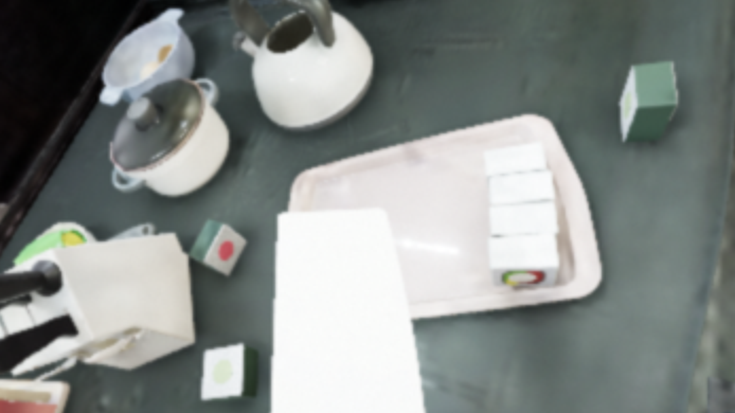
How long is the dark grey pot lid, measured along its longest visible side?
A: 4.6 inches
B: 2.1 inches
C: 1.0 inches
A
Along the viewing direction, how far away is the dark grey pot lid?
A: 21.8 inches
B: 15.2 inches
B
